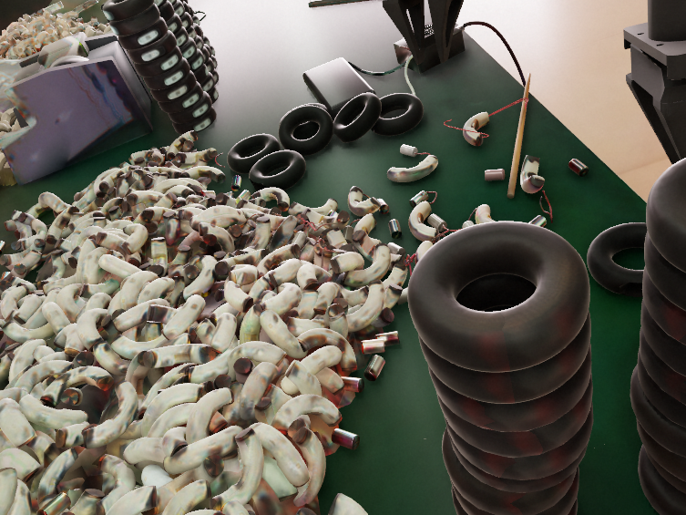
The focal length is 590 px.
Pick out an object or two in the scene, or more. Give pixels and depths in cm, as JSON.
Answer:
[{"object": "curved tube", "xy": [533, 185], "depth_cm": 54.5}, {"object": "black ring", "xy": [597, 265], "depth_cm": 45.9}, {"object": "purple box", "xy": [67, 99], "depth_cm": 89.5}]

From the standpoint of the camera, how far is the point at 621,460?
364 millimetres

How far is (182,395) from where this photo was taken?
1.390ft

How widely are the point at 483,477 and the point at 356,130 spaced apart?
506 millimetres

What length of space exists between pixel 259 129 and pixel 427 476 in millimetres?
591

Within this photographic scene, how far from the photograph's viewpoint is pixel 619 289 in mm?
447

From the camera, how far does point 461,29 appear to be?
0.823 m

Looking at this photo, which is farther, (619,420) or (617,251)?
(617,251)

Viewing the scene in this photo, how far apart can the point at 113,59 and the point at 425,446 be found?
759mm

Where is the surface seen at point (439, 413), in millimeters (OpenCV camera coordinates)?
(70, 113, 425)

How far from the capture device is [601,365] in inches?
16.37

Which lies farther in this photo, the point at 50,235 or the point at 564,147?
the point at 50,235

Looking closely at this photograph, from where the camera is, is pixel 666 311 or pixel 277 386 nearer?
pixel 666 311

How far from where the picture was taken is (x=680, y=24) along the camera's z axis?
0.326 metres

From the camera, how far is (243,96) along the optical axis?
0.957 m

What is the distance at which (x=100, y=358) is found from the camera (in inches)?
18.88

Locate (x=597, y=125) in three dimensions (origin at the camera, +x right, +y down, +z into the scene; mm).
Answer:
(809, -420, 1867)

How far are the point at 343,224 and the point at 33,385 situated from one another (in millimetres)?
304
